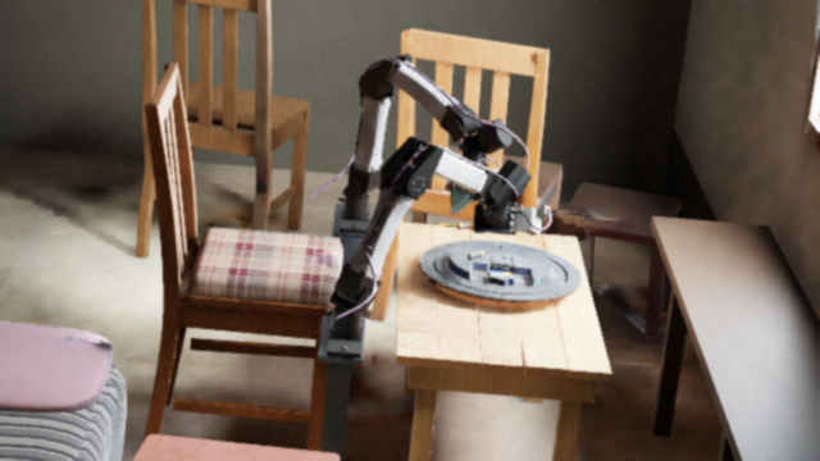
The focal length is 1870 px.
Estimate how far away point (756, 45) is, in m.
5.257
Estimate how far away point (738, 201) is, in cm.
532.1
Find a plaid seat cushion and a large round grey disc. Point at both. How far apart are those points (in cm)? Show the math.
Plaid seat cushion: pixel (304, 274), depth ≈ 437.1 cm
Large round grey disc: pixel (542, 282), depth ≈ 447.5 cm
Difference in the image plane ≈ 56.4 cm
Depth difference = 447.5 - 437.1 = 10.4 cm
Straight-line distance = sqrt(difference in the image plane^2 + depth difference^2) = sqrt(56.4^2 + 10.4^2) = 57.4 cm
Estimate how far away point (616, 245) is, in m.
6.162
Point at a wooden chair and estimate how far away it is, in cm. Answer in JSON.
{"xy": [224, 109], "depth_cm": 557.8}
